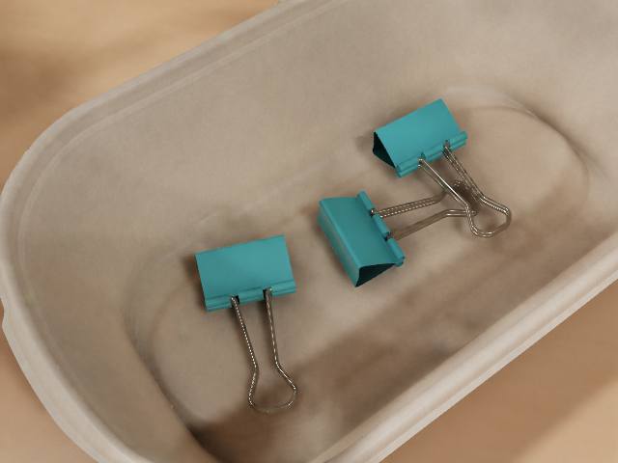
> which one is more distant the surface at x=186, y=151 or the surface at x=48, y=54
the surface at x=48, y=54
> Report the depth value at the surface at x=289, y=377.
7.5 inches
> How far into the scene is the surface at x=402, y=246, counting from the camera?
8.5 inches
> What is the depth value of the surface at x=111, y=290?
7.9 inches
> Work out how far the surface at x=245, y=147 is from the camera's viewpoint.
8.5 inches
